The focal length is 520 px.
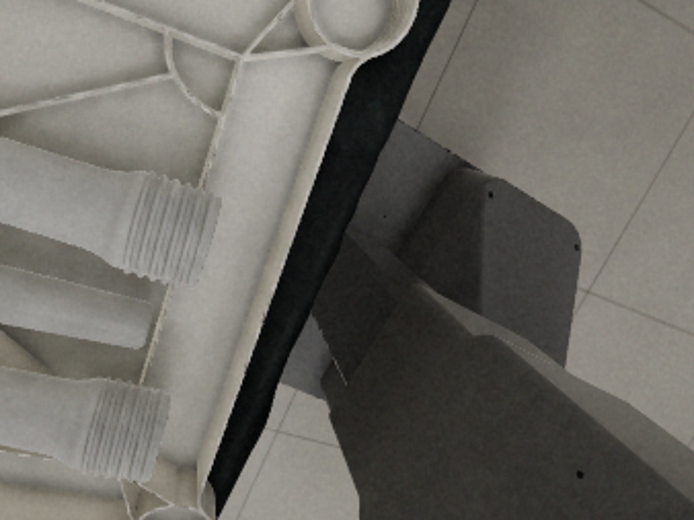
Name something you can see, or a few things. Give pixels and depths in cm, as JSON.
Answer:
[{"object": "white table leg", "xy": [152, 233], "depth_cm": 23.0}]

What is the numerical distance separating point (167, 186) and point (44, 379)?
12.8 centimetres

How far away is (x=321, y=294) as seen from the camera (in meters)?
0.72

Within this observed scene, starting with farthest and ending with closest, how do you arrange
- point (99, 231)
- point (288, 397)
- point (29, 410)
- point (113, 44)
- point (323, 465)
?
point (323, 465) → point (288, 397) → point (113, 44) → point (29, 410) → point (99, 231)

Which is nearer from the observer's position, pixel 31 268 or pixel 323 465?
pixel 31 268

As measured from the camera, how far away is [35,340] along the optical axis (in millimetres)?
313

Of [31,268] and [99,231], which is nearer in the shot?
[99,231]

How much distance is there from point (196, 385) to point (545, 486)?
22.2 cm

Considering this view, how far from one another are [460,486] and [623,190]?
45.84 inches

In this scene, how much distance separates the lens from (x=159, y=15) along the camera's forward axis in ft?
0.91

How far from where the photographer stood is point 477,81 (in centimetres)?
112.8

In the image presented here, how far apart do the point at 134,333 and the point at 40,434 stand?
68 mm

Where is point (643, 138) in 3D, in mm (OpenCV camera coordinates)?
(663, -275, 1278)

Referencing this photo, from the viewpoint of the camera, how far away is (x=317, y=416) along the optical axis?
1.28 m

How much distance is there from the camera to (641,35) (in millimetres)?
1196

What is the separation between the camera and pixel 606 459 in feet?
0.88

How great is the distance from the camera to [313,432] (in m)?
1.30

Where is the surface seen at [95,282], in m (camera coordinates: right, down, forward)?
(-0.161, 0.015, 0.313)
